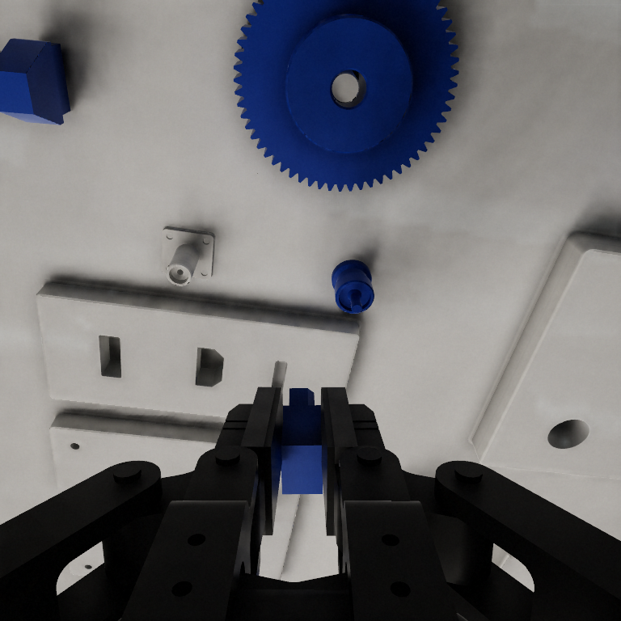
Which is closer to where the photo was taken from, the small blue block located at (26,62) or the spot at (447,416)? small blue block located at (26,62)
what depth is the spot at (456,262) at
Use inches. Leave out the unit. 7.2
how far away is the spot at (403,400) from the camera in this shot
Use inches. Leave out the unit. 8.6
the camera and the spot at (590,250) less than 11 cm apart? no
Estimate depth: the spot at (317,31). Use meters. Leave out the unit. 0.125
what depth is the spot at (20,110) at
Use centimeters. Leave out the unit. 12.9
